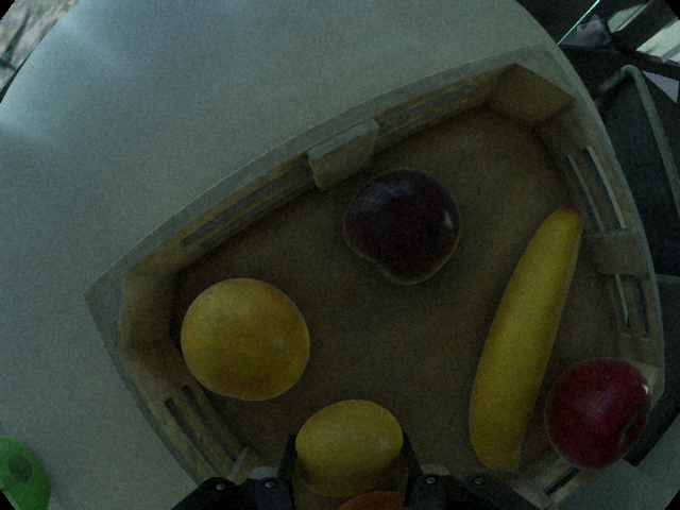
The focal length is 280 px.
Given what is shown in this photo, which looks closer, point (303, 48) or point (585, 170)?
point (585, 170)

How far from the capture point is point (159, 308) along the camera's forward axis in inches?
5.50

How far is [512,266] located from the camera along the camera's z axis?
0.15m

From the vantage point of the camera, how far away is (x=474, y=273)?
153mm

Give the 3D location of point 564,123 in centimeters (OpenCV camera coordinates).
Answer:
(14.1, -8.2, 12.6)

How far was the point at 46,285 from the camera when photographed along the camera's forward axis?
6.33 inches

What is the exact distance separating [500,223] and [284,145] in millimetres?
132

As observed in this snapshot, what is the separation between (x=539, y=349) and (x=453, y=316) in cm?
5.4

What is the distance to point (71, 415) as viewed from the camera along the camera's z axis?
0.16m

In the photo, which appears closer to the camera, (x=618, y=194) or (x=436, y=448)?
(x=618, y=194)

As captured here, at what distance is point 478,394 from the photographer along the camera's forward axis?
0.13 meters

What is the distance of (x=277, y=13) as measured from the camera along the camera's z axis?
16.6 centimetres

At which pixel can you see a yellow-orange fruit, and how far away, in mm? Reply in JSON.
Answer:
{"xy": [247, 324], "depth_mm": 100}

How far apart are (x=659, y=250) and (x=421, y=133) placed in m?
0.62

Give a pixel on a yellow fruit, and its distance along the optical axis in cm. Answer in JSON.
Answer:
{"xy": [329, 447], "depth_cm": 9.8}

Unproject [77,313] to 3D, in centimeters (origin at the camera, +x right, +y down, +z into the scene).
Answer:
(-21.7, 4.9, 16.0)

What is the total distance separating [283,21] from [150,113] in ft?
0.41

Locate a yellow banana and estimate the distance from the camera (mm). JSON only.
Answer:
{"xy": [542, 302], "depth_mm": 115}

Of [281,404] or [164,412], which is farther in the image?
[281,404]

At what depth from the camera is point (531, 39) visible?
16.4 cm

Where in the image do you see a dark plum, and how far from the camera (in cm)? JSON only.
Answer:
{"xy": [398, 238], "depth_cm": 10.6}

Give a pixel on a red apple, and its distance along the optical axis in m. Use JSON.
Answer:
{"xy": [595, 408], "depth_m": 0.093}
